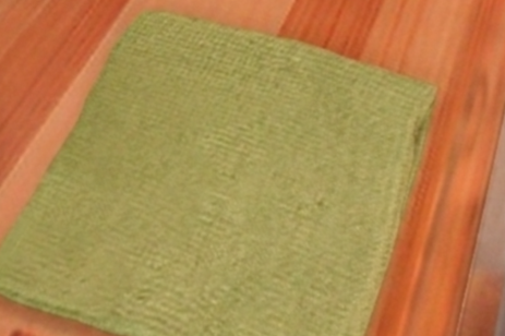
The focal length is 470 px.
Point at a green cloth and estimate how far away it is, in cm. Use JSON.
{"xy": [227, 158], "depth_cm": 13.8}
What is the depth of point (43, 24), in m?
0.17
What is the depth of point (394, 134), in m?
0.14
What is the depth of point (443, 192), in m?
0.14
